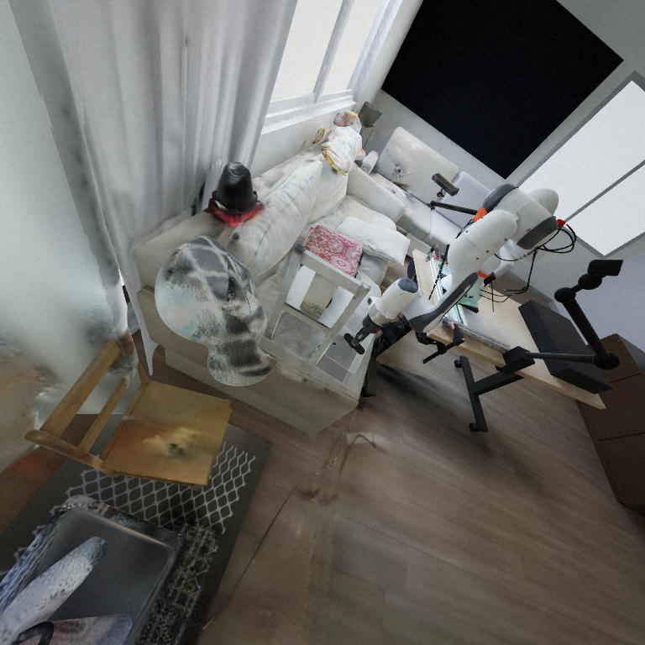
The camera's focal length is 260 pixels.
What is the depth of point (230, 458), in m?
1.18
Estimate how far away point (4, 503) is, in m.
0.85
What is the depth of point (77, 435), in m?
1.01
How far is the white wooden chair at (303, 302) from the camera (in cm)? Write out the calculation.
True size ~ 26.4 cm
Edges: (280, 289), (343, 326)
Size in the image = sqrt((343 - 280)**2 + (326 - 289)**2) = 73 px
Distance from the camera = focal length * true size / size in the image = 260 * 26.4 / 73 = 94.0 cm
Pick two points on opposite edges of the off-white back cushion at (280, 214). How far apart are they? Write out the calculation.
True size ~ 22.3 cm
Edges: (264, 199), (299, 232)
Size in the image = sqrt((299 - 264)**2 + (232 - 199)**2) = 48 px
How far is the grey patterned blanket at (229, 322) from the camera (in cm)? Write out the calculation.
True size ~ 43.6 cm
Edges: (169, 255), (272, 370)
Size in the image = sqrt((272 - 169)**2 + (370 - 255)**2) = 154 px
Distance from the camera = focal length * true size / size in the image = 260 * 43.6 / 154 = 73.6 cm
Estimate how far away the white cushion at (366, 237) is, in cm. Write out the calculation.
True size ~ 52.6 cm
Edges: (337, 228), (407, 251)
Size in the image = sqrt((407 - 337)**2 + (251 - 228)**2) = 74 px
Distance from the camera = focal length * true size / size in the image = 260 * 52.6 / 74 = 184.8 cm
